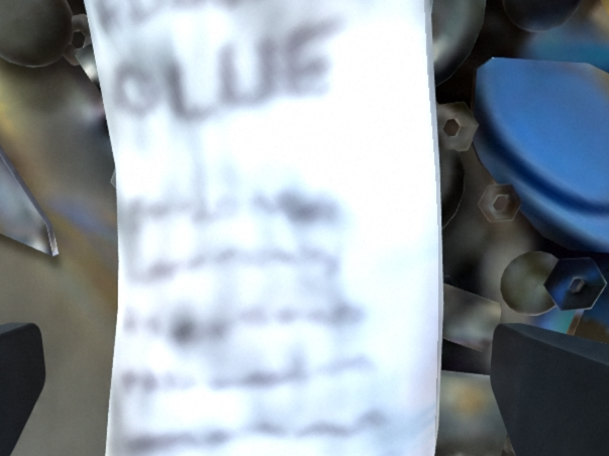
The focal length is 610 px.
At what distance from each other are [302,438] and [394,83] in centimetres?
5.2

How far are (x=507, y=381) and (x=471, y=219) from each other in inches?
1.75

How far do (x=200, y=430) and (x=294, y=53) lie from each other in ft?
0.181

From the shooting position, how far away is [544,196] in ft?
0.401

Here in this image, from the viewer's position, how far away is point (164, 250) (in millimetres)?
89

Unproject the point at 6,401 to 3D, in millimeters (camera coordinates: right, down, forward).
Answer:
(-42, 24, 84)

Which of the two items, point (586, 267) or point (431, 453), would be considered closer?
point (431, 453)

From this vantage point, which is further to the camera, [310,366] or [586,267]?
[586,267]

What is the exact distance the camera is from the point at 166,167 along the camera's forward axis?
0.088 meters

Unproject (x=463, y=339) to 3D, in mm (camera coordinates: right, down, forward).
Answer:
(31, 22, 120)

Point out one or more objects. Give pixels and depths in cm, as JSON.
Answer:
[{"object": "dark grey disc", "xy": [39, 26], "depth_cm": 11.2}]

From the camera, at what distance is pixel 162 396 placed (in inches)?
3.55

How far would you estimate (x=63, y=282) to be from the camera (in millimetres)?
129

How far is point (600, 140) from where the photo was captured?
0.120m

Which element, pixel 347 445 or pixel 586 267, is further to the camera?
pixel 586 267

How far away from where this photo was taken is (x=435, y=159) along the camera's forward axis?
8.9cm

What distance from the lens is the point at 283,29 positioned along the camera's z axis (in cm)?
7.9

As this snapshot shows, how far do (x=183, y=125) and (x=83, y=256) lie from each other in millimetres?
55
